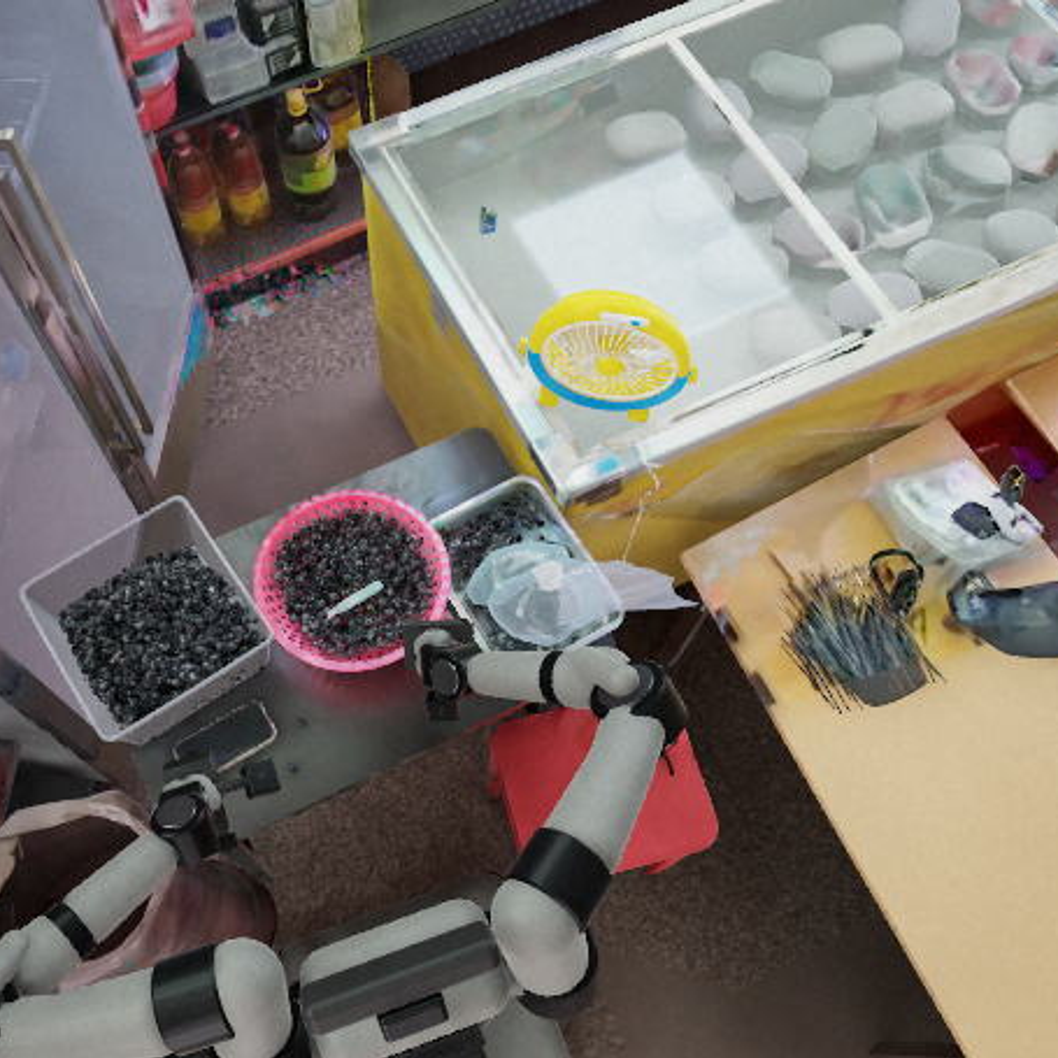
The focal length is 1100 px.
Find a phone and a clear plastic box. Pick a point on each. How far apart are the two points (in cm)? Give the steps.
Phone: pixel (238, 726), depth ≈ 175.0 cm
Clear plastic box: pixel (91, 568), depth ≈ 178.4 cm
Difference across the image ≈ 34.9 cm
Depth difference = 178.4 - 175.0 = 3.4 cm
Distance = sqrt(difference across the image^2 + depth difference^2) = sqrt(34.9^2 + 3.4^2) = 35.1 cm
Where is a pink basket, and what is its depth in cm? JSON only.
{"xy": [384, 501], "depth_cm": 180.7}
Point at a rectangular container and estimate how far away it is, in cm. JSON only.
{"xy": [547, 508], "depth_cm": 186.0}
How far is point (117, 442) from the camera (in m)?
2.140
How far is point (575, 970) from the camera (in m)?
1.068
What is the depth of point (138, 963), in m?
1.704
